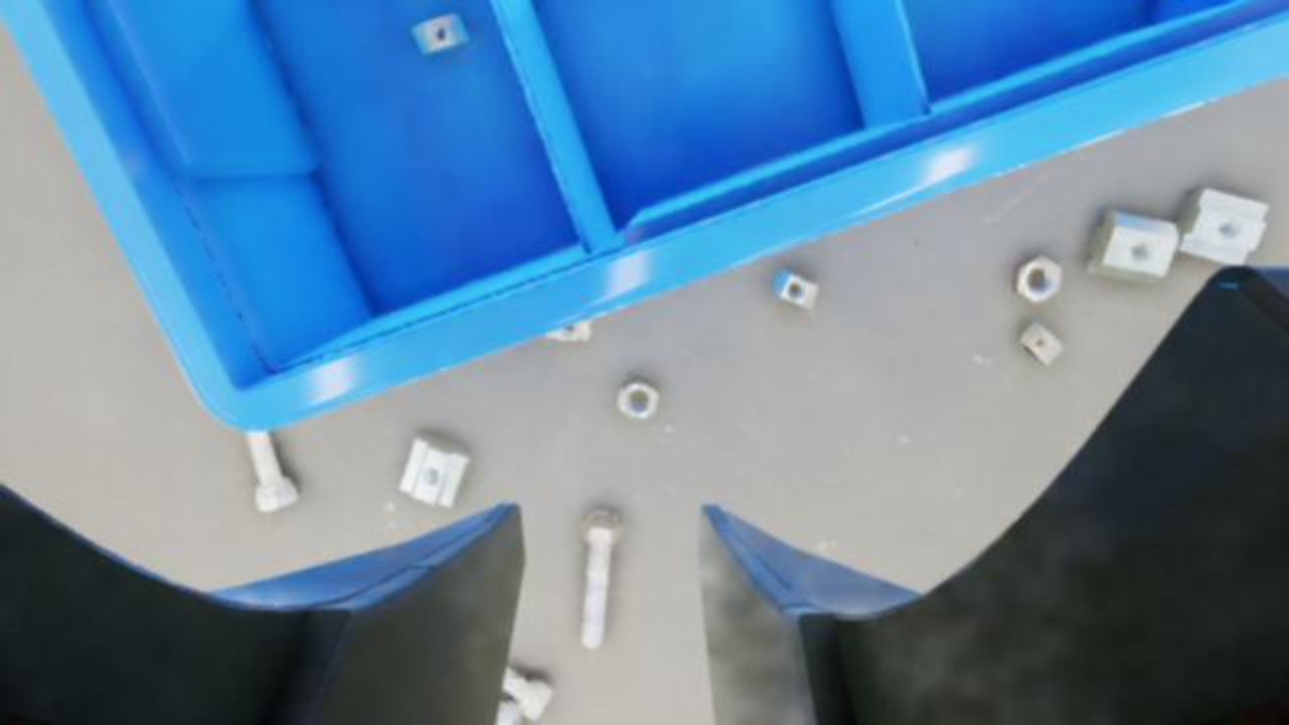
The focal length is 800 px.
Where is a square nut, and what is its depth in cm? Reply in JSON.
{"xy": [446, 476], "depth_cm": 26.6}
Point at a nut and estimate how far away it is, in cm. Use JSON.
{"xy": [1243, 224], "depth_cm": 23.3}
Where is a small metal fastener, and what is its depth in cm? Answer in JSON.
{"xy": [810, 291], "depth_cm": 24.7}
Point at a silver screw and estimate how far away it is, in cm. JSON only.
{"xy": [532, 707], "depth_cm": 28.1}
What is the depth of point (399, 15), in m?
0.233
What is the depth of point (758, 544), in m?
0.096
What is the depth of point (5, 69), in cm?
24.8
